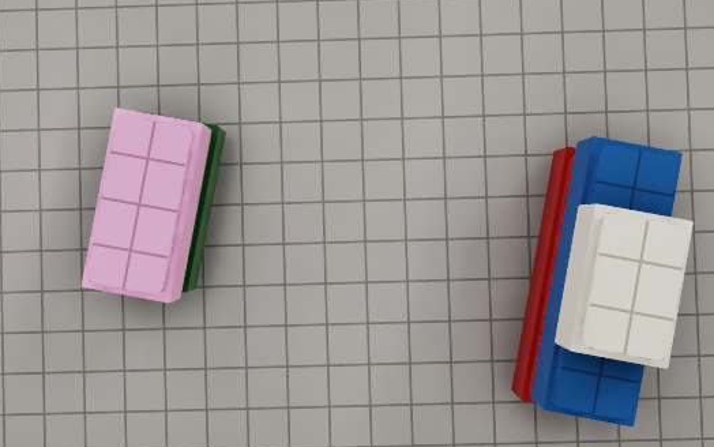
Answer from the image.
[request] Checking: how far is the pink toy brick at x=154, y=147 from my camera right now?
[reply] 5.9 inches
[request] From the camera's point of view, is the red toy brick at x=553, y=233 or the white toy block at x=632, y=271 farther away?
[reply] The red toy brick
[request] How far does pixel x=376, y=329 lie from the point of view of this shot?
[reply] 6.8 inches
